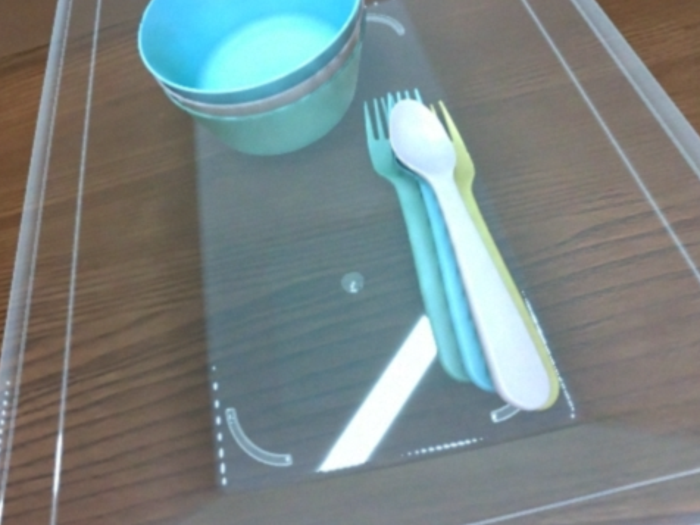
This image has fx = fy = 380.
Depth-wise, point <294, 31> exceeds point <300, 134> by 3 cm.
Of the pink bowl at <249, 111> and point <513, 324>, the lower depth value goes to point <513, 324>.
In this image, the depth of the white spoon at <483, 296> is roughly 16 cm.
